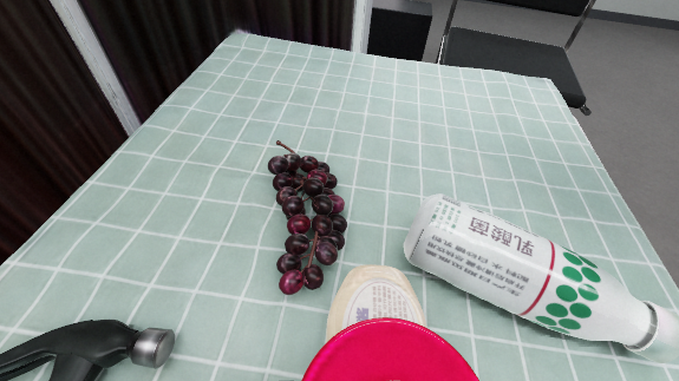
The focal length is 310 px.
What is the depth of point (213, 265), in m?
0.28
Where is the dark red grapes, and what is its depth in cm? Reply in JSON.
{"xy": [294, 280], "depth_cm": 25.8}
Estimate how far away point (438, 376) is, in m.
0.16
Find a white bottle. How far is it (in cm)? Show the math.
Location: (550, 281)
Opposite edges: (516, 314), (550, 240)
Span in pixels = √((550 − 516)² + (314 − 240)²) = 81 px
Actual span ≈ 6.4 cm
Distance from the camera = focal length × actual span / span in pixels = 310 × 6.4 / 81 = 24.5 cm
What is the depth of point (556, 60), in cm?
119.9
